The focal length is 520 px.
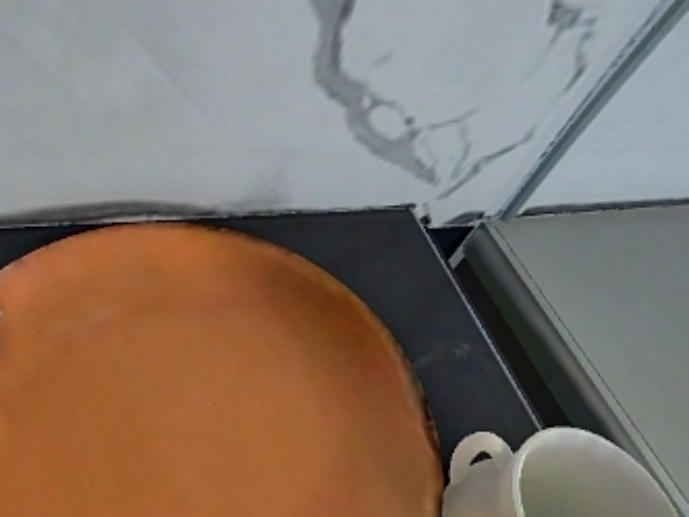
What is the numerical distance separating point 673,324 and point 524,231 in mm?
115

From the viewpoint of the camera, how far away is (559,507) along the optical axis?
24.6cm

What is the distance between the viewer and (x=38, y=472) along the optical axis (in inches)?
7.19

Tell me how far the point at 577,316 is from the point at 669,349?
64 mm

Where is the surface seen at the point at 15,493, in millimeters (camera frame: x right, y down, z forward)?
(-128, 90, 175)

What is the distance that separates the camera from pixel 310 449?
0.762ft

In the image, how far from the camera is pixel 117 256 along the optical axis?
24.5cm

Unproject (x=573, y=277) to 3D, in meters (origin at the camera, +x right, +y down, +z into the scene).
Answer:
(0.151, 0.016, 0.400)

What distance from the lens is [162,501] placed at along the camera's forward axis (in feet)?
0.636

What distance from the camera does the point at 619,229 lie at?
18.12 inches

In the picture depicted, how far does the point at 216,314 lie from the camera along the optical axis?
260 millimetres

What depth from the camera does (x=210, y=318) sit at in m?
0.257

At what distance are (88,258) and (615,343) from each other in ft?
1.071

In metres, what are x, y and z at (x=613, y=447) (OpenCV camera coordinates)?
(0.097, 0.073, 0.214)

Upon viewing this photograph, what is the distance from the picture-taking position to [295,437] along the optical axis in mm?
233
